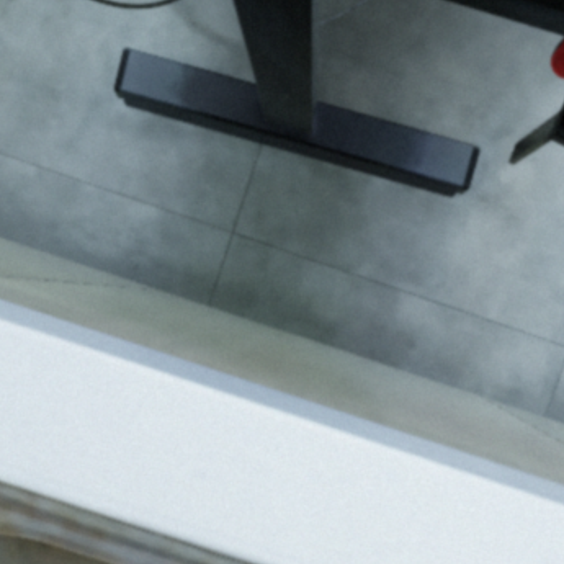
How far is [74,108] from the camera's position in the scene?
1107mm

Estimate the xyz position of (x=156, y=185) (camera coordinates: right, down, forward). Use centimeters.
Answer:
(-20.6, -15.3, 109.6)

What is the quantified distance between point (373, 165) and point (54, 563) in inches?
30.35

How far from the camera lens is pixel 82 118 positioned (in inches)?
43.54

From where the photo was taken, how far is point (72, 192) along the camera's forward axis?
110.4 centimetres

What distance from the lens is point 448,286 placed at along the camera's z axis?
1.063 metres

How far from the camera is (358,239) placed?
1074 mm

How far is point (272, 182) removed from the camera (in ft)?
3.560

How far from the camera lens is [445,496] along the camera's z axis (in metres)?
0.217

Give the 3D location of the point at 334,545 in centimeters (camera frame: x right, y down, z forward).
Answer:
(1.9, 9.4, 21.9)

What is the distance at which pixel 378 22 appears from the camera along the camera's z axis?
1083 millimetres

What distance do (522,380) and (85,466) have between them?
0.959m

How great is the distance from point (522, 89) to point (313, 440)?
0.996 metres

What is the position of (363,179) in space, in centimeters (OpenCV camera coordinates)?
(13.7, -16.4, 107.7)

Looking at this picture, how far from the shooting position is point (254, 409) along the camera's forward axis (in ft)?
0.729

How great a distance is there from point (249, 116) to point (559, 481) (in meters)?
0.802
